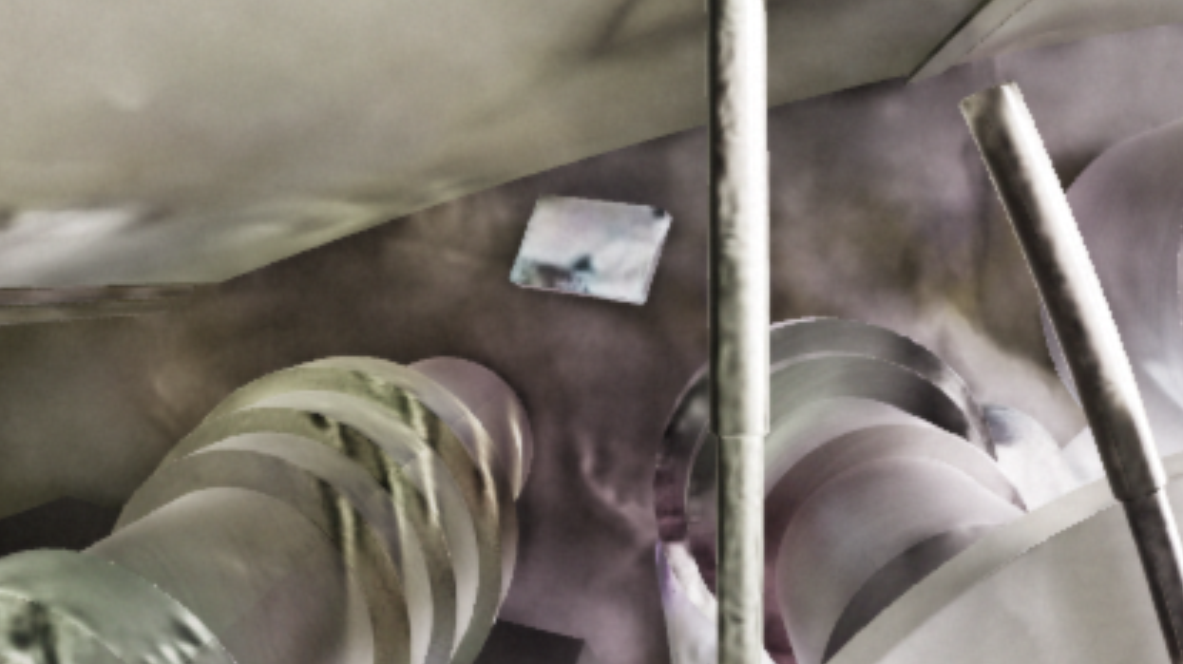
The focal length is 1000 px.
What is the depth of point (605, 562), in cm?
79.5
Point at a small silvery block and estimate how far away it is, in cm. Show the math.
Location: (605, 243)
Edge pixels: (525, 238), (657, 256)
Apparent span = √((657 − 525)² + (256 − 238)²) = 133 px
Actual span ≈ 10.1 cm
Depth = focal length × actual span / apparent span = 1000 × 10.1 / 133 = 75.9 cm
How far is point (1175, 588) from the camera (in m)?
0.138
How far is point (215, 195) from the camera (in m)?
0.456
